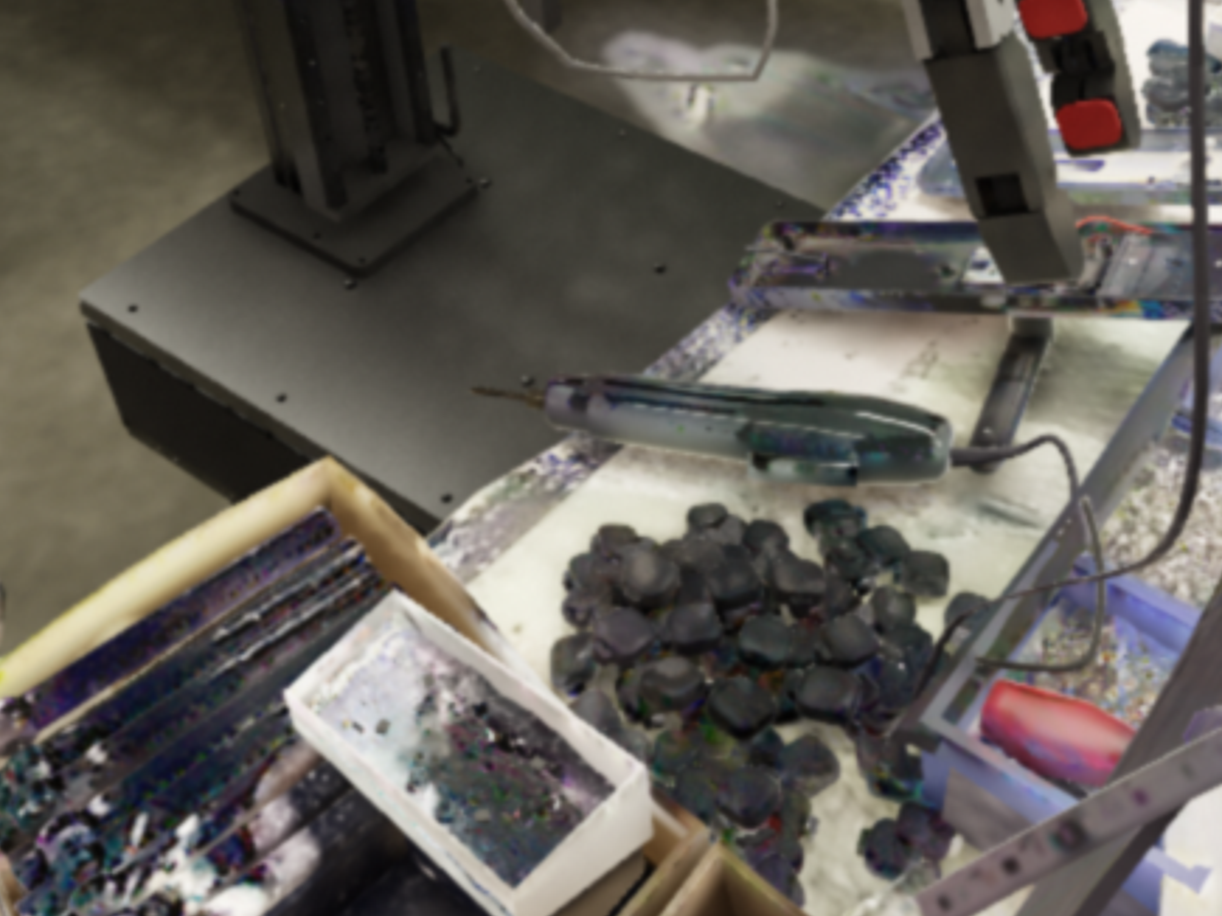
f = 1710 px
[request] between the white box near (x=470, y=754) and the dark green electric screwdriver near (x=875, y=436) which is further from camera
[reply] dark green electric screwdriver
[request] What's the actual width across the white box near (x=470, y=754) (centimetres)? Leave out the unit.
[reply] 8.2
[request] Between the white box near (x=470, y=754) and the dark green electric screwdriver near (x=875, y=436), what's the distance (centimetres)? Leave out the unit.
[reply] 30.2
